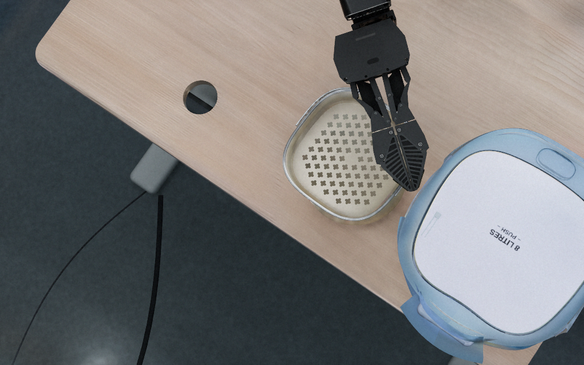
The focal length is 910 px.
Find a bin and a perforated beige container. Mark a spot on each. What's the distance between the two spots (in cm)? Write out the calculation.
Bin: at (471, 267), depth ≈ 90.3 cm
Perforated beige container: at (309, 126), depth ≈ 110.8 cm
Gap in the image plane ≈ 22.0 cm
Depth gap = 110.8 - 90.3 = 20.5 cm
Distance = √(gap in the image plane² + depth gap²) = √(22.0² + 20.5²) = 30.1 cm
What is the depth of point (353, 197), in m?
1.085
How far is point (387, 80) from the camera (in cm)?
99.2
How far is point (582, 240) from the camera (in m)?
0.893
